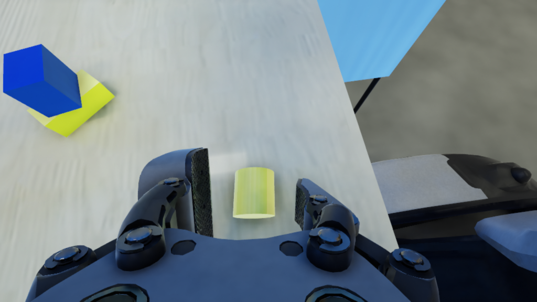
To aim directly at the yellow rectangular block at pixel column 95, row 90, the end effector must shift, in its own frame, up.
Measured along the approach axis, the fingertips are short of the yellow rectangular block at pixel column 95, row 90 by 6.4 centimeters.
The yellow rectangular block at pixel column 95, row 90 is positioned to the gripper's left.
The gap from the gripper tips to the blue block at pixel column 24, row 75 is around 17.3 centimeters.
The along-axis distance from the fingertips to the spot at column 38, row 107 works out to 3.5 centimeters.
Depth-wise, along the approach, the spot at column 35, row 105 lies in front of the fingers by 3.3 centimeters.
